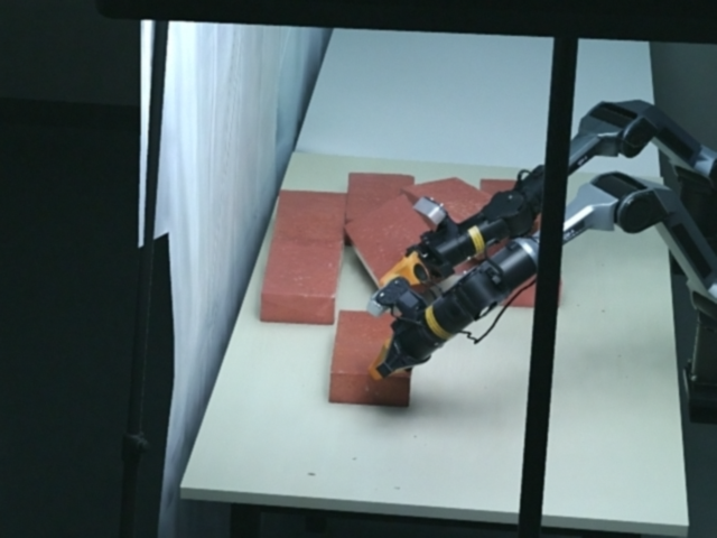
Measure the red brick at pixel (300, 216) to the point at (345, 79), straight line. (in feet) ~3.1 feet.
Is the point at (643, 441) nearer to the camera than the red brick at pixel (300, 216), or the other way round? The point at (643, 441).
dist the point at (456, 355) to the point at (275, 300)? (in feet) ~1.0 feet.
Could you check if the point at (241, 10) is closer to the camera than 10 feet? Yes.
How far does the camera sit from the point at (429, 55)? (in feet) ~17.8 feet.
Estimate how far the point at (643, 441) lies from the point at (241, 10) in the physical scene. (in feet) ~4.5 feet.
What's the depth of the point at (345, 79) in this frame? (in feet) ~17.2 feet.
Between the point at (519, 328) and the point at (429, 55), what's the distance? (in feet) ~4.8 feet.
